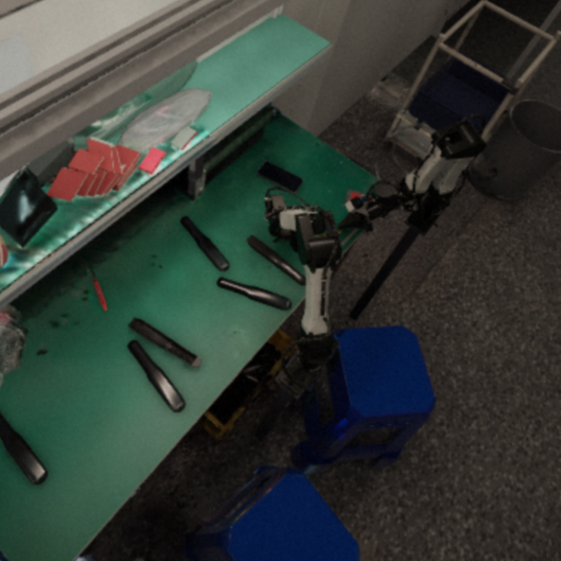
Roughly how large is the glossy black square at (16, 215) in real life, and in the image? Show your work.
Real size: about 11.8 cm
Edges: (4, 230), (41, 190)
Size in pixels = sqrt((41 - 4)^2 + (230 - 190)^2) = 54 px
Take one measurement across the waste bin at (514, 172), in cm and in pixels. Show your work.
Real size: about 36.2 cm
Edges: (499, 127), (546, 174)
Size in pixels = sqrt((546 - 499)^2 + (174 - 127)^2) = 66 px
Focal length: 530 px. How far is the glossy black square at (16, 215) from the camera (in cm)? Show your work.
Distance = focal length * real size / size in pixels = 530 * 11.8 / 54 = 115.8 cm
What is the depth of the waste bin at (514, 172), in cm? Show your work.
Distance = focal length * real size / size in pixels = 530 * 36.2 / 66 = 290.7 cm
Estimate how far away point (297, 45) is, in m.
1.66
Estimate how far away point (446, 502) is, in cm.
214.6
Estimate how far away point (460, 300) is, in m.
2.70
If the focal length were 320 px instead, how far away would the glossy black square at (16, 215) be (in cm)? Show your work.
Distance = focal length * real size / size in pixels = 320 * 11.8 / 54 = 69.9 cm
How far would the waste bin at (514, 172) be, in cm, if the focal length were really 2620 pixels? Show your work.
Distance = focal length * real size / size in pixels = 2620 * 36.2 / 66 = 1437.0 cm
